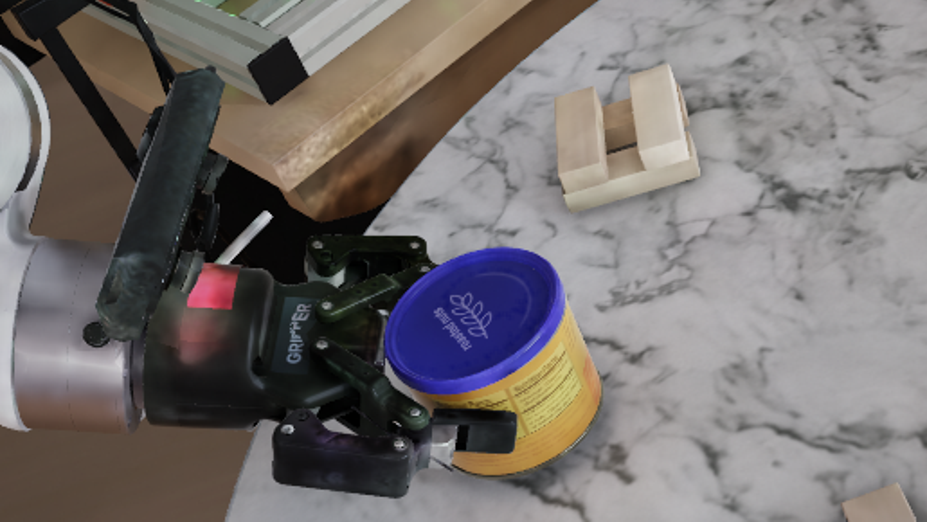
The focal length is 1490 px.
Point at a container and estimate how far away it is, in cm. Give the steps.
Pixel: (515, 310)
Endpoints: (388, 363), (559, 277)
Size in pixels = √((559 - 388)² + (363 - 277)²) = 191 px
True size ≈ 8.6 cm
Depth = focal length · true size / size in pixels = 1490 · 8.6 / 191 = 67.1 cm
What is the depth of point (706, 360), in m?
0.709
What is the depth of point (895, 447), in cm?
63.4
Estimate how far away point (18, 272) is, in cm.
64.2
